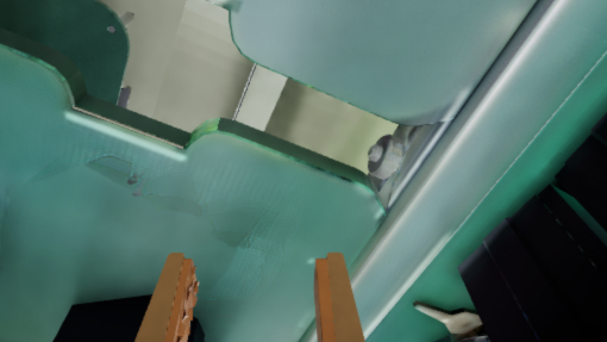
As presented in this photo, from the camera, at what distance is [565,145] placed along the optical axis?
300 mm

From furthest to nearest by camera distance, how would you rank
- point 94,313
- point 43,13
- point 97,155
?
point 43,13
point 94,313
point 97,155

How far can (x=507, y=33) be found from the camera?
26.6 centimetres

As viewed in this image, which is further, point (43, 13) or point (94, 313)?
point (43, 13)

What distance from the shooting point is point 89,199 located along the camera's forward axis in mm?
320

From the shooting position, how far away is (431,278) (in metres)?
0.363

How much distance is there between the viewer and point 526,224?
1.031ft

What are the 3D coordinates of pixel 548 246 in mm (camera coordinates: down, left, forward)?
(49, -159, 291)

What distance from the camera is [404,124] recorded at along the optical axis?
295 millimetres

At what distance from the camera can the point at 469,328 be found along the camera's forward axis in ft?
1.275

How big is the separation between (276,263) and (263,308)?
5.5cm

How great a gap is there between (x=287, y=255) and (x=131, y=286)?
0.140m

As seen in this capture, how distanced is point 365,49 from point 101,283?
28.8 cm

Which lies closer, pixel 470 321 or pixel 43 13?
pixel 470 321

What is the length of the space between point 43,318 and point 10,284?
4.7 centimetres

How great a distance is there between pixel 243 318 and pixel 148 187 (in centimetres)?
15.7

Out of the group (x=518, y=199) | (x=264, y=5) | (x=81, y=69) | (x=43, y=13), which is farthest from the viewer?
(x=81, y=69)

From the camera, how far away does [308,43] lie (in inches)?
10.44

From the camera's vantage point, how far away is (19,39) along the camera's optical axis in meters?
0.273

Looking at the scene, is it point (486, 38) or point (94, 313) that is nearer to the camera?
point (486, 38)

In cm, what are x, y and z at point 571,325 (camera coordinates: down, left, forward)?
(8.7, -15.1, 25.0)

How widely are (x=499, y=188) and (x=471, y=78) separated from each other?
0.285 feet

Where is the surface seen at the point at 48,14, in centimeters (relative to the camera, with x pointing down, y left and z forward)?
(-24.9, 40.9, 68.7)
